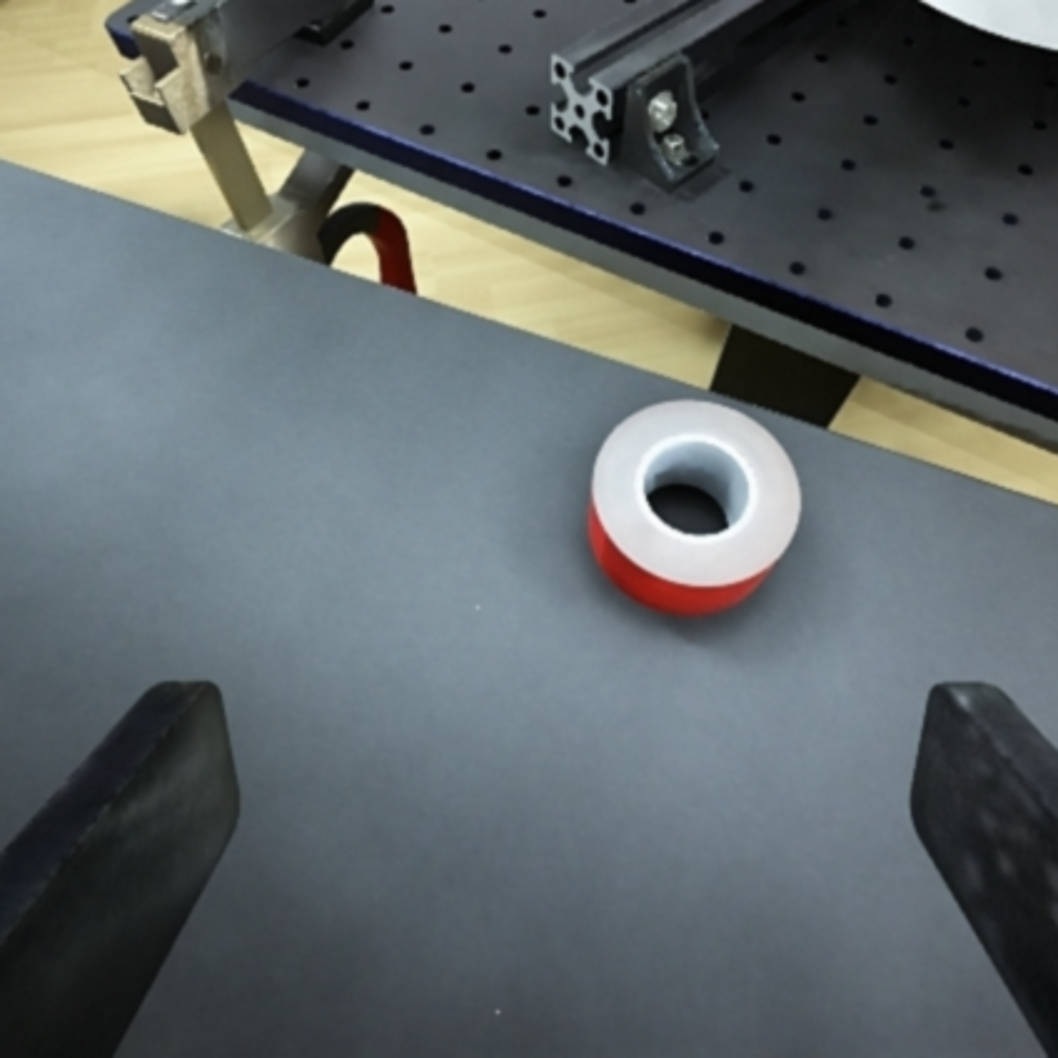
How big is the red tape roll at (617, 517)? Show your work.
Real size ≈ 5.6 cm
Edge pixels: (628, 596), (747, 417)
Size in pixels = √((747 - 628)² + (596 - 417)²) = 215 px
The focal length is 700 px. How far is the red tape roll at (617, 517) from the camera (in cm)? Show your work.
Depth = focal length · real size / size in pixels = 700 · 5.6 / 215 = 18.2 cm
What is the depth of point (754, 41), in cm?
28.7
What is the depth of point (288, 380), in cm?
21.9
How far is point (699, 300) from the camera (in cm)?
27.4
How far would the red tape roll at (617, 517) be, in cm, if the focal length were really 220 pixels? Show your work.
Depth = focal length · real size / size in pixels = 220 · 5.6 / 215 = 5.7 cm
